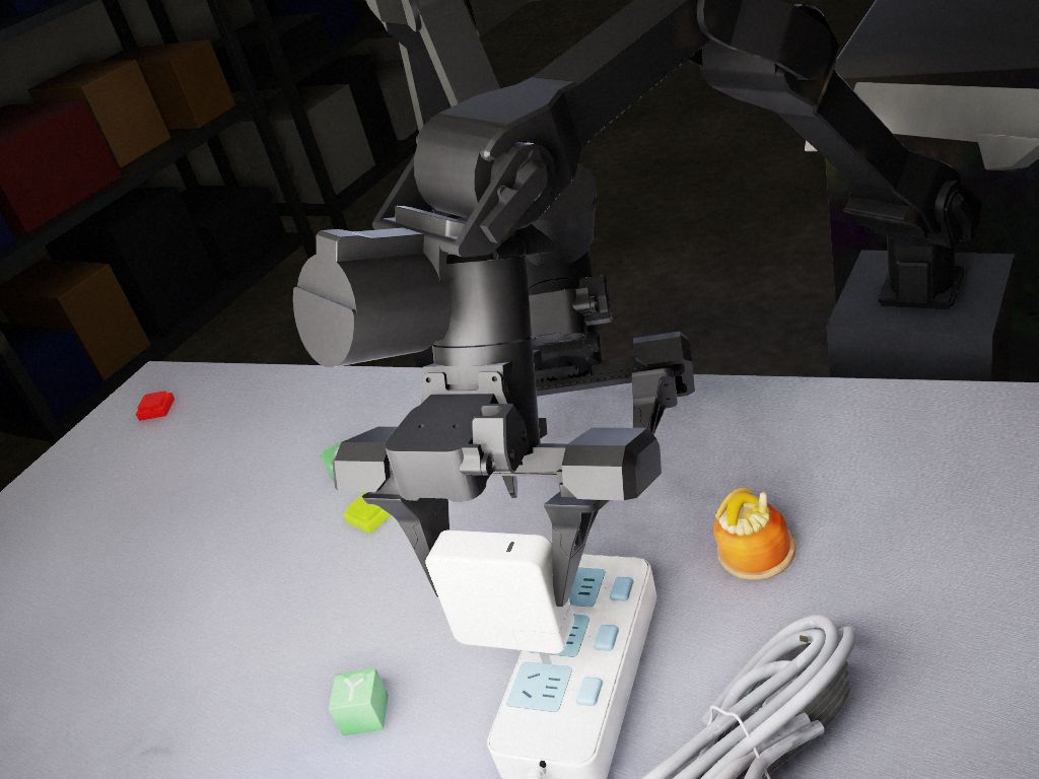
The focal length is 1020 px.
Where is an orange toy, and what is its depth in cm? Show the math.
Location: (741, 542)
Endpoints: (729, 494), (771, 577)
Apparent size = sqrt((771 - 729)^2 + (577 - 494)^2) = 93 px
Real size ≈ 6.4 cm
Depth = focal length * real size / apparent size = 1020 * 6.4 / 93 = 70.2 cm
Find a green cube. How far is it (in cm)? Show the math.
Location: (351, 714)
Endpoints: (353, 671), (363, 732)
Apparent size = sqrt((363 - 353)^2 + (732 - 671)^2) = 62 px
Real size ≈ 3.9 cm
Depth = focal length * real size / apparent size = 1020 * 3.9 / 62 = 64.2 cm
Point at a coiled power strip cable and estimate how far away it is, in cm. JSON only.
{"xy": [799, 704], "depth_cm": 56.3}
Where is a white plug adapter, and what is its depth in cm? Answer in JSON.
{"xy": [507, 572], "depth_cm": 57.6}
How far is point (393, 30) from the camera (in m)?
0.92
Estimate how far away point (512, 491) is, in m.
0.72
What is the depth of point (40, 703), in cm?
77.1
